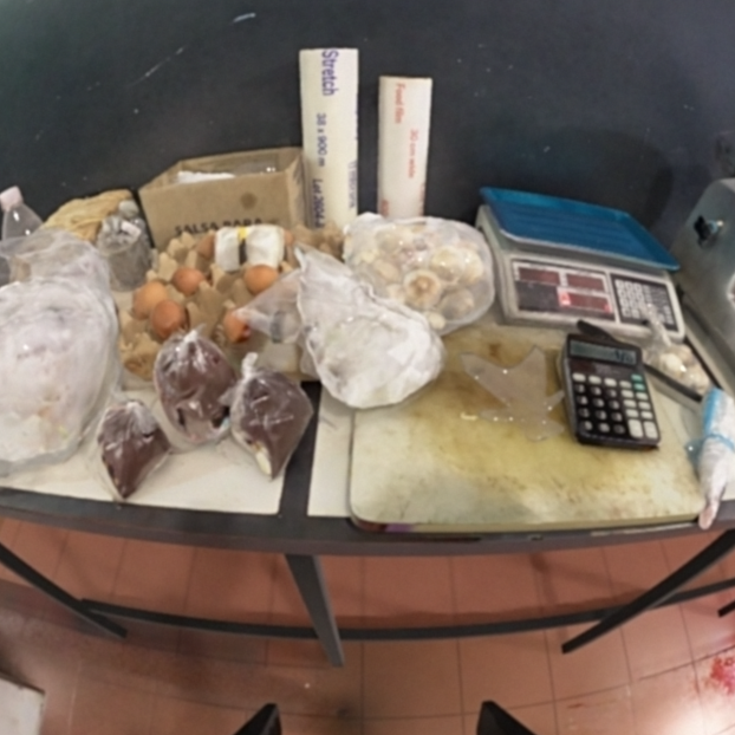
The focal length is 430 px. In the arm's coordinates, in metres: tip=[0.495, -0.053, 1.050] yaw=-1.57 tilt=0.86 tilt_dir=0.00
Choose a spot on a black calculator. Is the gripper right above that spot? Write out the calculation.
Black calculator: pixel (624, 421)
Going straight down, the gripper lands at: (365, 728)
Error right in the picture ~ 0.282 m
Error up in the picture ~ 0.270 m
Picture right, in the arm's axes = (cos(yaw), sin(yaw)) = (cos(-1.57), sin(-1.57)) = (0.001, -1.000)
Picture up, in the arm's axes = (-sin(yaw), cos(yaw)) = (1.000, 0.001)
Move = error right * picture right + error up * picture up = 0.282 * (0.001, -1.000) + 0.270 * (1.000, 0.001) = (0.270, -0.282) m
Target = tip + move = (0.495, -0.053) + (0.270, -0.282) = (0.765, -0.335) m
Distance to move = sqrt(0.270**2 + (-0.282)**2) = 0.390 m
Lined up (within 0.02 m)? 0.390 >= 0.02, so no
